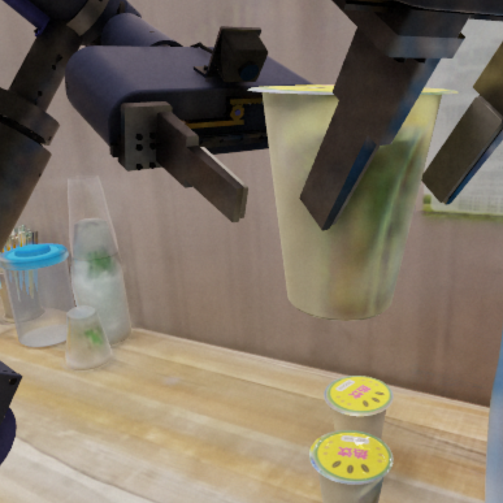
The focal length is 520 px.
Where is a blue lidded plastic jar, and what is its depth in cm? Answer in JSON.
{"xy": [35, 316], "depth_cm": 110.1}
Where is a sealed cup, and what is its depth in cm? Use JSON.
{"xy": [346, 491], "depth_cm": 55.9}
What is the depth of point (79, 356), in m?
1.01
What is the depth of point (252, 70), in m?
0.31
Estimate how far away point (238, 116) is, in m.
0.33
